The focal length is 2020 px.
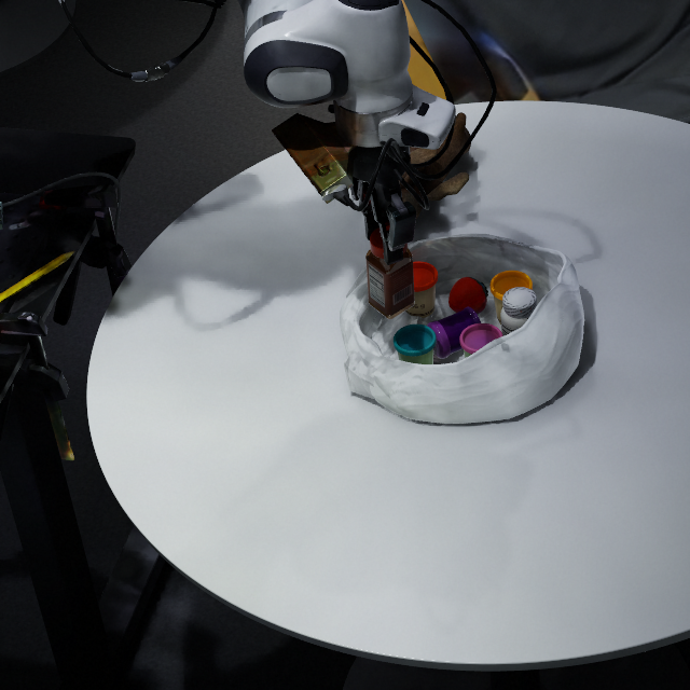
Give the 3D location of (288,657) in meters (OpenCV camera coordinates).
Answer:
(-0.085, 0.471, 3.051)

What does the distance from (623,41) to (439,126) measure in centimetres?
140.1

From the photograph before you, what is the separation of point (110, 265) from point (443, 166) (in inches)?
17.84

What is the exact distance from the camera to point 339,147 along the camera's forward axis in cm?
222.0

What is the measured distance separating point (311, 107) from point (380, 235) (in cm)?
180.8

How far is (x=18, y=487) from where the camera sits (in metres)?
2.68

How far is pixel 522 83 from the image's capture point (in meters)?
3.45

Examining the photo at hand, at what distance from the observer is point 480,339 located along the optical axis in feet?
7.80

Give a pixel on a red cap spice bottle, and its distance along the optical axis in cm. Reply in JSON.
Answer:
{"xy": [390, 294], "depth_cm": 238.8}

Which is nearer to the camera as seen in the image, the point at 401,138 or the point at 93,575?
the point at 401,138

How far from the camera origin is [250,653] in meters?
3.06

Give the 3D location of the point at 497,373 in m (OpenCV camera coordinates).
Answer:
(0.174, 0.033, 2.311)

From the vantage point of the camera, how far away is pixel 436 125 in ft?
7.21

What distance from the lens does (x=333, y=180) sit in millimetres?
2177

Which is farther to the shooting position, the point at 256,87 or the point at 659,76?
the point at 659,76

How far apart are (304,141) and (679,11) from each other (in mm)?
1494

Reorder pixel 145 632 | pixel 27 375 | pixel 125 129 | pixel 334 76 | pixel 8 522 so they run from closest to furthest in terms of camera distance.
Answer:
pixel 334 76 → pixel 27 375 → pixel 145 632 → pixel 8 522 → pixel 125 129

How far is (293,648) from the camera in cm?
306.3
